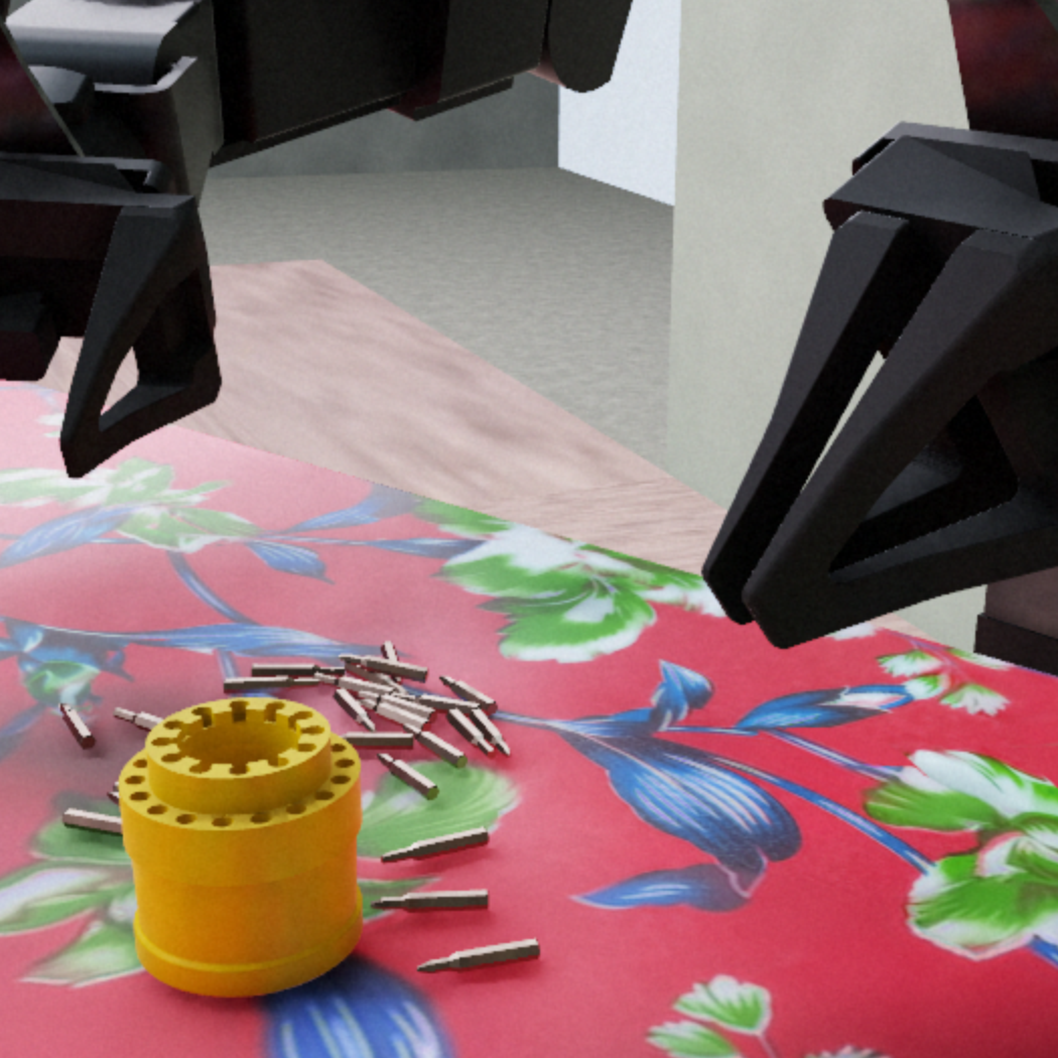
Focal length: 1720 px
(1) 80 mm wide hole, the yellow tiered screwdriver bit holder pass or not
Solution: yep
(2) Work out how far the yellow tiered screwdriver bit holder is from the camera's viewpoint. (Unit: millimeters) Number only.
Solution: 351
